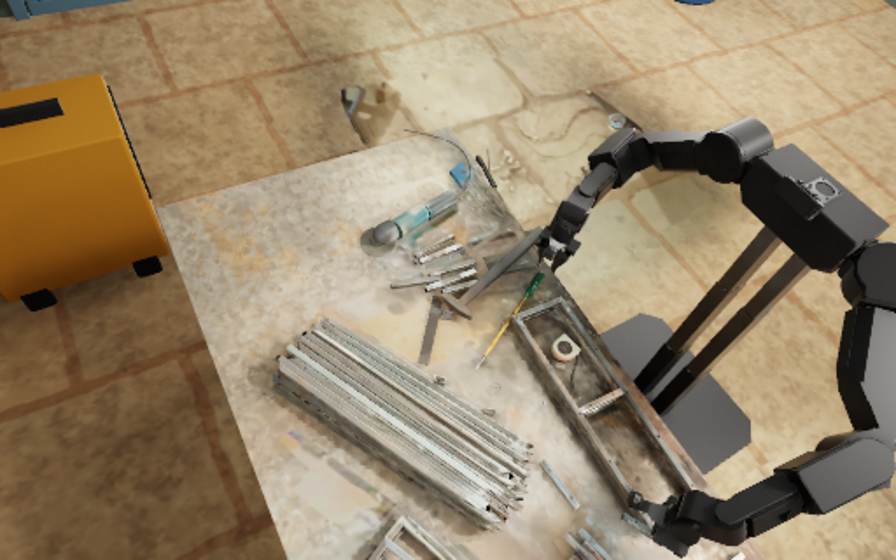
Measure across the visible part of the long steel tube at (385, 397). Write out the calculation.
True span ≈ 58.9 cm
Edge pixels: (301, 338), (512, 486)
Span in pixels = √((512 - 301)² + (486 - 338)²) = 258 px
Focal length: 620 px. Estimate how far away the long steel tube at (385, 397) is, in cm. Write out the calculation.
Depth = focal length · true span / span in pixels = 620 · 58.9 / 258 = 141.5 cm
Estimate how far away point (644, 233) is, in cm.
306.0
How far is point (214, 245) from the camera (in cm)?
169.8
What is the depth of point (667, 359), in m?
2.006
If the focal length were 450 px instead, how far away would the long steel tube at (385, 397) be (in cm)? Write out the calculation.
Depth = focal length · true span / span in pixels = 450 · 58.9 / 258 = 102.7 cm
